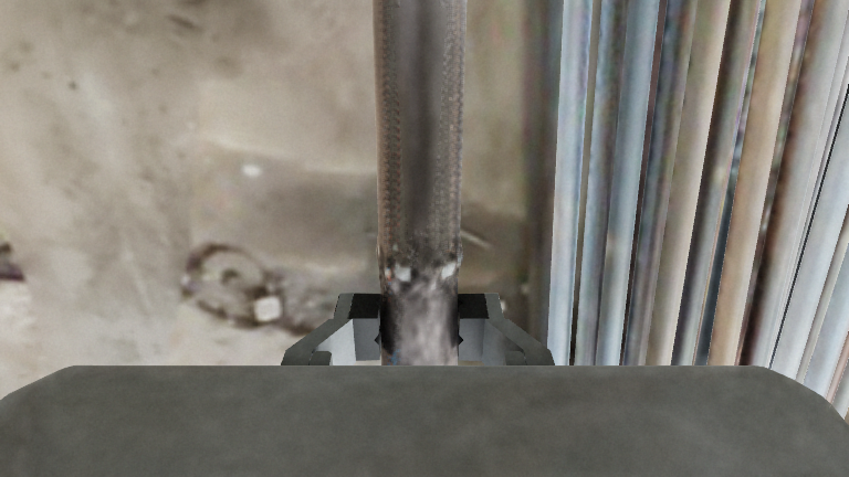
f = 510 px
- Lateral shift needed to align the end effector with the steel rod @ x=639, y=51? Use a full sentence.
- The left-right offset of the steel rod @ x=639, y=51 with respect to the end effector is 3 inches to the right.
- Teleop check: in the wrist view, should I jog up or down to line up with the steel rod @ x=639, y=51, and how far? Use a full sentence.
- In the wrist camera image, the vertical offset of the steel rod @ x=639, y=51 from the gripper's pointing line is 3 inches up.
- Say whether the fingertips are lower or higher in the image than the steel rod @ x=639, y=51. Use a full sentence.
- In the image, the fingertips appear lower than the steel rod @ x=639, y=51.
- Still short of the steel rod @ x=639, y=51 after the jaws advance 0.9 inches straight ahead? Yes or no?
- Yes
